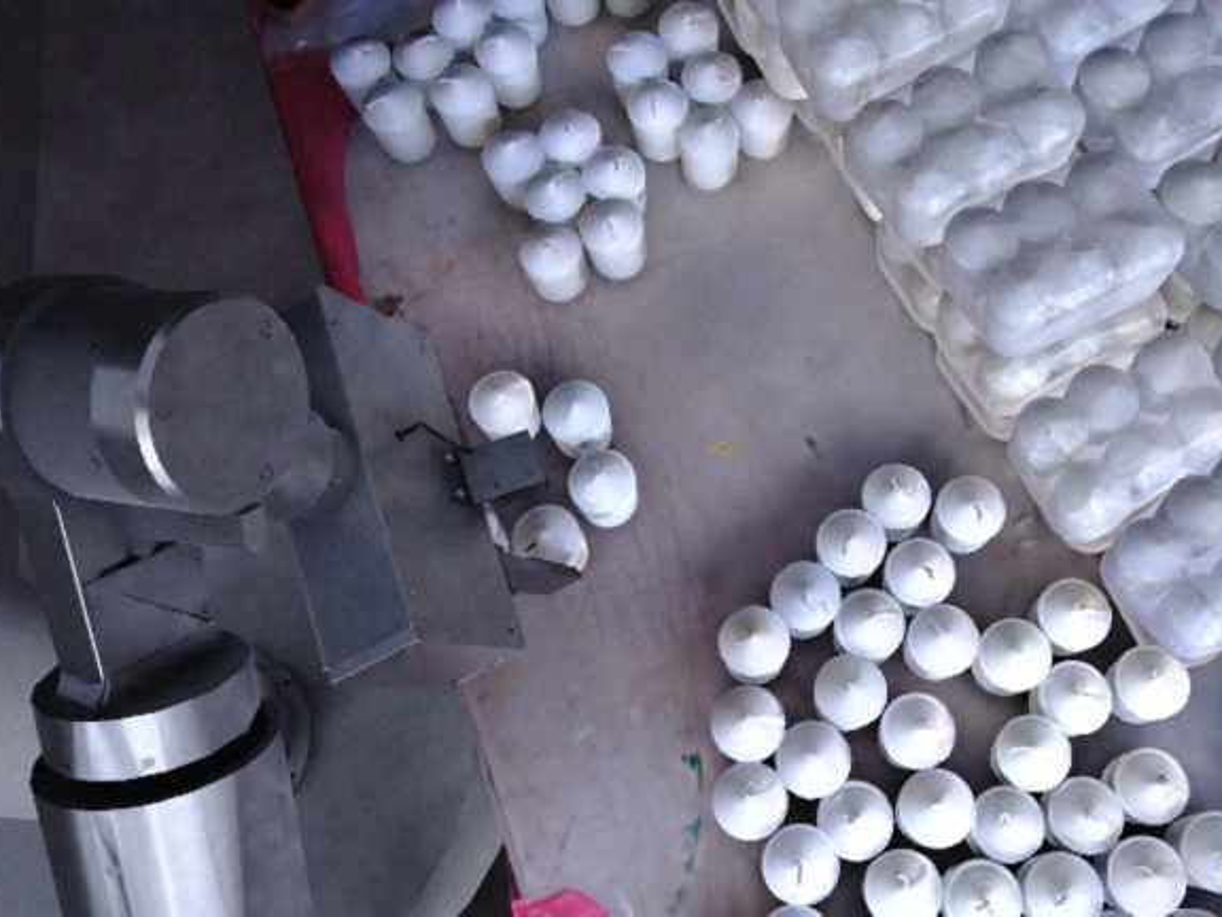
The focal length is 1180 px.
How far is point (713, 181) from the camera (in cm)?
75.1
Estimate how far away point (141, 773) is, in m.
0.340
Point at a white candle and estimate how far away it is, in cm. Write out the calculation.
Position in the image: (741, 731)
Edge pixels: (747, 686), (747, 762)
Apparent span = 762 − 686 = 76 px
True span ≈ 3.8 cm
Distance from the camera = focal length × true span / apparent span = 1180 × 3.8 / 76 = 59.0 cm
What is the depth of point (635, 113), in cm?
73.5
